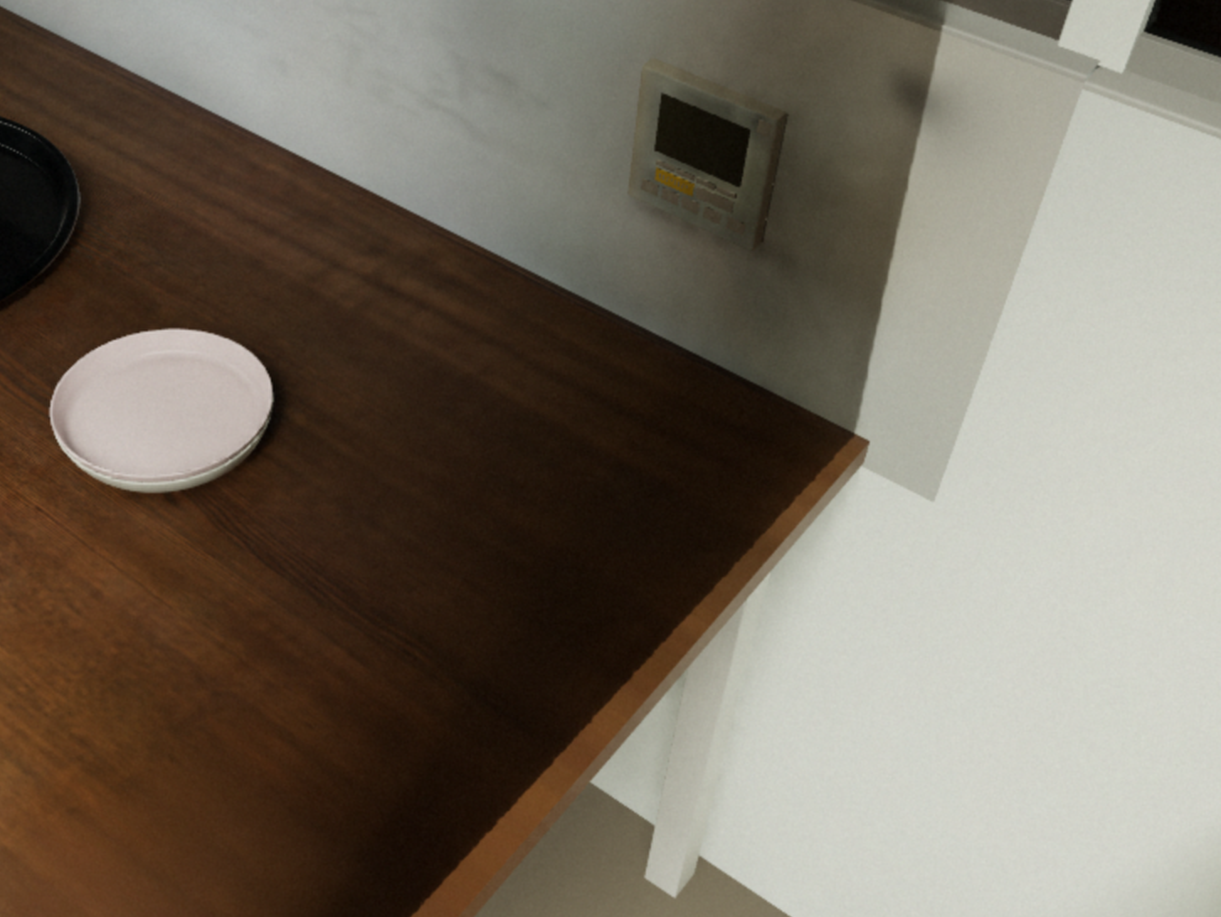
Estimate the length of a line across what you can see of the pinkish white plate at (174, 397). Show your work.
True span ≈ 18.2 cm
Edges: (50, 406), (270, 406)
Span in the image = 270 - 50 = 220 px
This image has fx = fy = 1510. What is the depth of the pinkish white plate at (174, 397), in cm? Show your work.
Distance from the camera = focal length * true span / span in the image = 1510 * 18.2 / 220 = 124.9 cm
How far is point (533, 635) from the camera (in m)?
1.127
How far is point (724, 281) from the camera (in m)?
1.262
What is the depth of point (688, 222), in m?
1.249
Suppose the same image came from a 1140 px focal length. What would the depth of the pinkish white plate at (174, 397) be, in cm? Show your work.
Distance from the camera = focal length * true span / span in the image = 1140 * 18.2 / 220 = 94.3 cm
